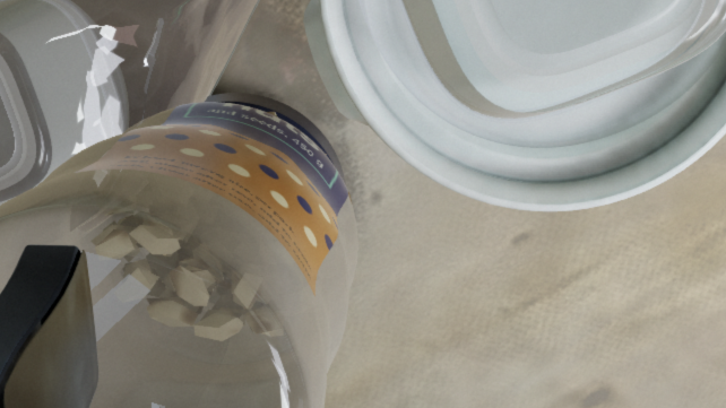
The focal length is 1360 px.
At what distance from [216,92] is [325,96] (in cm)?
3.4

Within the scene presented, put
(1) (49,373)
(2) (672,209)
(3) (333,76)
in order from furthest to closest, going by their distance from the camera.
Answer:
(2) (672,209) > (3) (333,76) > (1) (49,373)

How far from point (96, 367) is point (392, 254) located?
261 mm

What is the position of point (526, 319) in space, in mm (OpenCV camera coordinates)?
(53, 37, 440)

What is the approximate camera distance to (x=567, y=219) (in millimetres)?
433

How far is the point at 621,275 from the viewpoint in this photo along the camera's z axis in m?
0.436

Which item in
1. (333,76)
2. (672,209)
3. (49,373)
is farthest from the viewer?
(672,209)

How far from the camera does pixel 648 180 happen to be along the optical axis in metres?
0.272

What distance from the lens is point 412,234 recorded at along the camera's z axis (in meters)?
0.437

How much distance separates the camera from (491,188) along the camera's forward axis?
0.278 meters

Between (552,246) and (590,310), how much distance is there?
0.025 meters

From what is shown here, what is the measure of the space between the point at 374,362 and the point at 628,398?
8.4cm

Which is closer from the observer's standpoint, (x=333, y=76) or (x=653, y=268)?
(x=333, y=76)

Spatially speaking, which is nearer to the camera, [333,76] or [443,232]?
[333,76]

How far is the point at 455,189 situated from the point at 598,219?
16.9cm

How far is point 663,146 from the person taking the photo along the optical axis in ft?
0.925

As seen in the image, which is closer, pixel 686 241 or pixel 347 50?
pixel 347 50

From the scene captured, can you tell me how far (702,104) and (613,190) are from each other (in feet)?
0.089

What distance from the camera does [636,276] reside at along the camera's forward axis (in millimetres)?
436

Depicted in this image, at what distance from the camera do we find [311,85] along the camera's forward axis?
16.91 inches

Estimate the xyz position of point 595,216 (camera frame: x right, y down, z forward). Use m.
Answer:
(0.074, 0.004, 0.433)

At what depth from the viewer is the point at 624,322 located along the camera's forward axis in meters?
0.439

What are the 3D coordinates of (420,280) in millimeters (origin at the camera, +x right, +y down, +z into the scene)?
(18, 25, 440)
